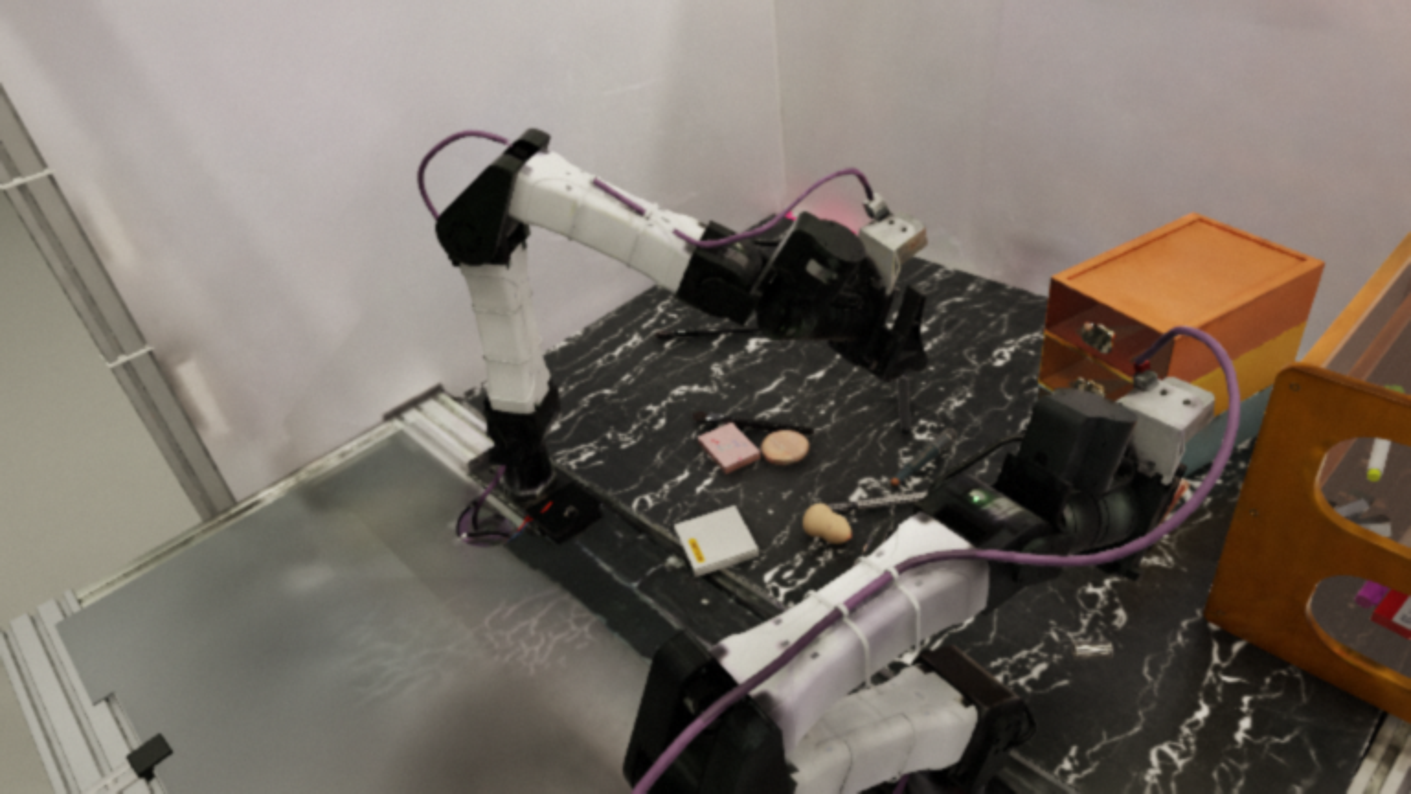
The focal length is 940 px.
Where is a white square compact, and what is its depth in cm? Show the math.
Pixel: (724, 537)
Edges: (683, 551), (747, 529)
Size in the image = sqrt((747 - 683)**2 + (551 - 529)**2) = 68 px
True size ~ 7.8 cm
Distance = focal length * true size / size in the image = 940 * 7.8 / 68 = 107.8 cm
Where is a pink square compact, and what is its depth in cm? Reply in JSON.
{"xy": [733, 451], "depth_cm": 118.7}
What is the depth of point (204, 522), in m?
1.224
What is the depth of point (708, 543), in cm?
106.1
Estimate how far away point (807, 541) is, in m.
1.064
